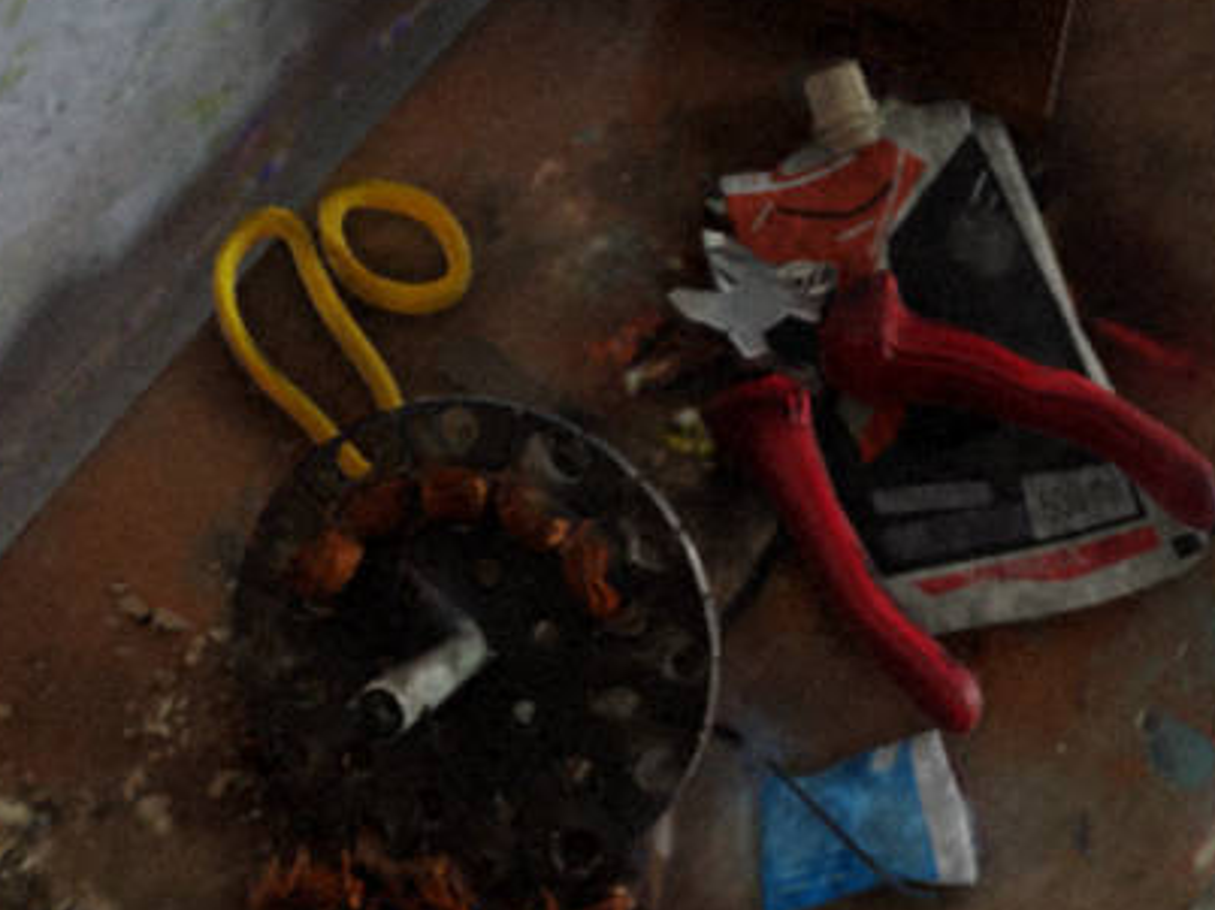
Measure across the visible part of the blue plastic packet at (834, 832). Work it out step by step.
Physical size ~ 6.0 cm
Endpoints: (762, 846), (963, 808)
Size in the image = sqrt((963 - 762)**2 + (846 - 808)**2) = 205 px
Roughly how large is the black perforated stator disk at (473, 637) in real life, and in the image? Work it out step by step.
Physical size ~ 14.2 cm
Endpoints: (242, 558), (713, 720)
Size in the image = sqrt((713 - 242)**2 + (720 - 558)**2) = 498 px
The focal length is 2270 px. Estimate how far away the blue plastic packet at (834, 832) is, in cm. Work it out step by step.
Depth = focal length * physical size / size in the image = 2270 * 6.0 / 205 = 66.4 cm
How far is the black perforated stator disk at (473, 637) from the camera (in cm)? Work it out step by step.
Depth = focal length * physical size / size in the image = 2270 * 14.2 / 498 = 64.7 cm
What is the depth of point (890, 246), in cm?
73.0
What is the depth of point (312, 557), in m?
0.637
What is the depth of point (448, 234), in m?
0.726
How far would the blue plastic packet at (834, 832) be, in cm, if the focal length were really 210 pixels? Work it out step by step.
Depth = focal length * physical size / size in the image = 210 * 6.0 / 205 = 6.1 cm
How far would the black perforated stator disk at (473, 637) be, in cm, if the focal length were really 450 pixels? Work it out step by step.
Depth = focal length * physical size / size in the image = 450 * 14.2 / 498 = 12.8 cm
